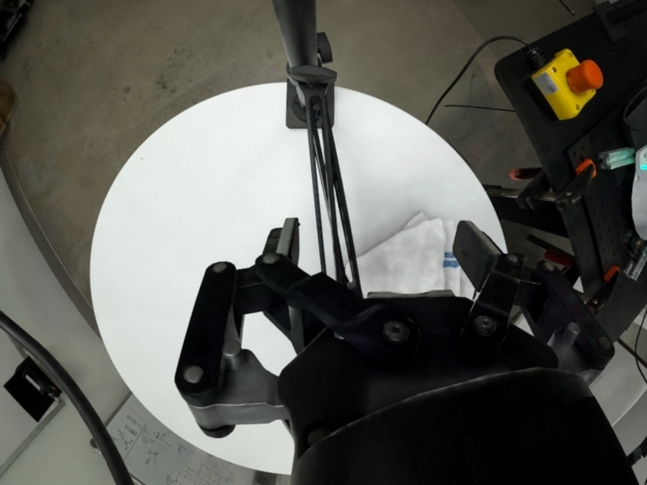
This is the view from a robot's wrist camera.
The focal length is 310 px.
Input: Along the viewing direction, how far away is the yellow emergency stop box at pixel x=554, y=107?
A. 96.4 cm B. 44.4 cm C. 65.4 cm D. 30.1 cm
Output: D.
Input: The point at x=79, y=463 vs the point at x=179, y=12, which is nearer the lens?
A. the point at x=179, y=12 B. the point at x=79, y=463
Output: B.
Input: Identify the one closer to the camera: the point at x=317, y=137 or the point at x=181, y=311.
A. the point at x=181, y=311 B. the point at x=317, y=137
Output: B.
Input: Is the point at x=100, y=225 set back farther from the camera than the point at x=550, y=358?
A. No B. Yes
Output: B.
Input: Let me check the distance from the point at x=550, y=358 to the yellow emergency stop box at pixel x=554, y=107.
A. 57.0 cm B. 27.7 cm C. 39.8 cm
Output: C.
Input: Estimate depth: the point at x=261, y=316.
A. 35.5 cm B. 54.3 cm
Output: B.
